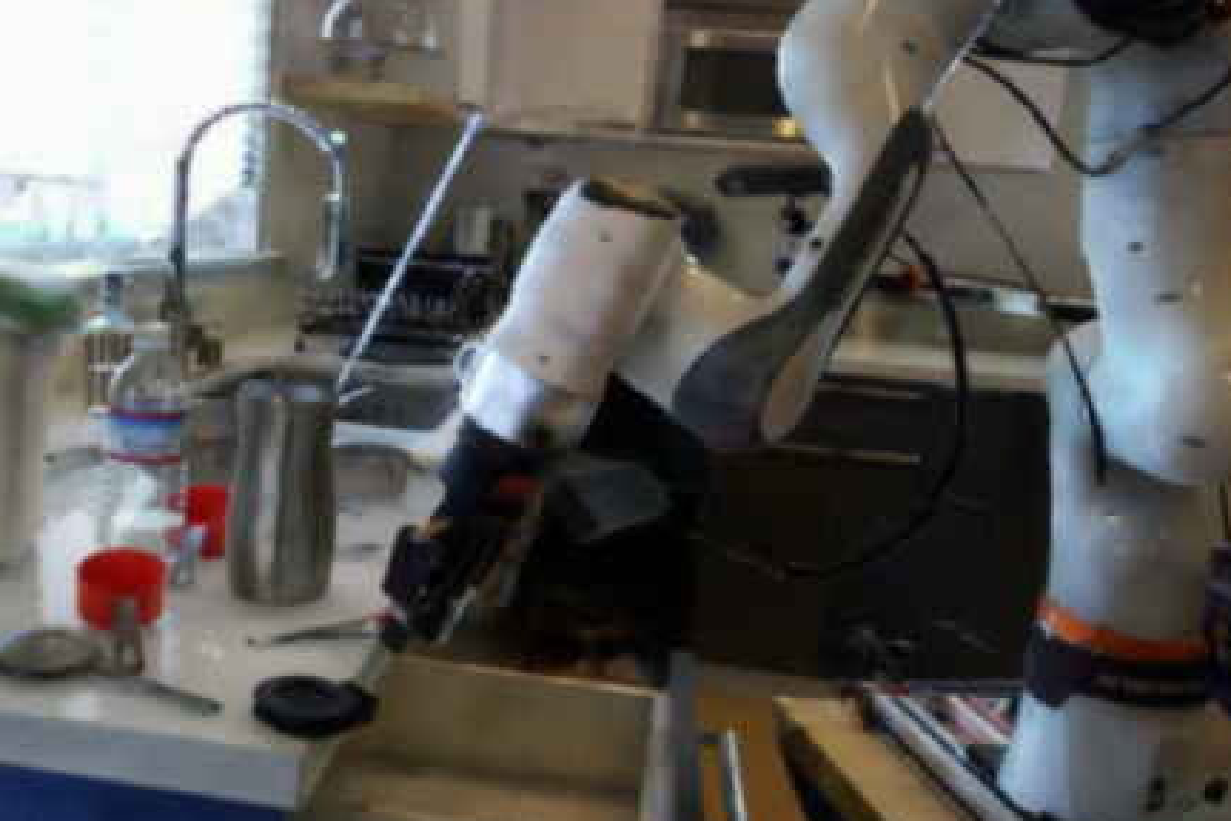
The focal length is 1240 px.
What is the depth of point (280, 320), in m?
2.72
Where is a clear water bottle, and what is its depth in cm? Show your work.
Position in the image: (158, 400)
Edges: (108, 457), (187, 460)
Size in the image = √((187 - 108)² + (460 - 457)²) = 79 px
Real size ≈ 6.0 cm
Distance = focal length × real size / size in the image = 1240 × 6.0 / 79 = 94.2 cm
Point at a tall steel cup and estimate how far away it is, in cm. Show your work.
Position in the image: (297, 525)
Edges: (277, 607), (285, 399)
Size in the image = √((285 - 277)² + (607 - 399)²) = 208 px
Real size ≈ 15.8 cm
Distance = focal length × real size / size in the image = 1240 × 15.8 / 208 = 94.2 cm
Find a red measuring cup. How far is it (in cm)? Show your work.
Position in the image: (129, 588)
Edges: (76, 611), (161, 611)
Size in the image = 161 - 76 = 85 px
Real size ≈ 5.7 cm
Distance = focal length × real size / size in the image = 1240 × 5.7 / 85 = 83.2 cm
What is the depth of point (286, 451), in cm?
91.6
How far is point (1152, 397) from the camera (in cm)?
85.1
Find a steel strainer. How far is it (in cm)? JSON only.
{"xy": [61, 645], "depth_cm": 77.9}
